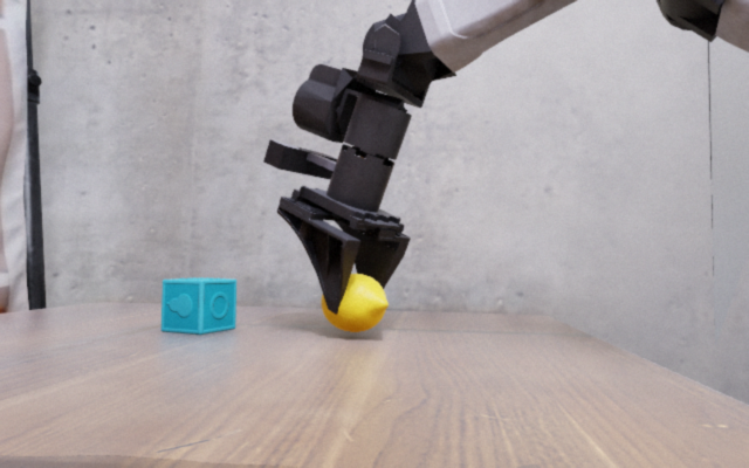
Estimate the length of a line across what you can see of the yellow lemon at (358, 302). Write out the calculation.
Real span: about 6.2 cm
Opposite edges: (330, 322), (381, 287)
Span in the image = sqrt((381 - 330)^2 + (322 - 287)^2) = 62 px
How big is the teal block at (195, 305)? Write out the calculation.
Real span: about 7.5 cm
Opposite edges: (161, 305), (236, 305)
Span in the image = 236 - 161 = 75 px
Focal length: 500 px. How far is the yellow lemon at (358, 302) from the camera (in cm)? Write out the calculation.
Depth = focal length * real span / span in the image = 500 * 6.2 / 62 = 50.0 cm
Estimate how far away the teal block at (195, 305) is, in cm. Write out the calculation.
Depth = focal length * real span / span in the image = 500 * 7.5 / 75 = 50.0 cm
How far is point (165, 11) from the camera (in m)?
0.89
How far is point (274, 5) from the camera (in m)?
0.86
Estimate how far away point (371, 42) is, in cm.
47.1
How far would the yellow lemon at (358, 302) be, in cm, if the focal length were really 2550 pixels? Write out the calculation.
Depth = focal length * real span / span in the image = 2550 * 6.2 / 62 = 255.0 cm
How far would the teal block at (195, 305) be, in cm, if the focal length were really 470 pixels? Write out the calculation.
Depth = focal length * real span / span in the image = 470 * 7.5 / 75 = 47.0 cm
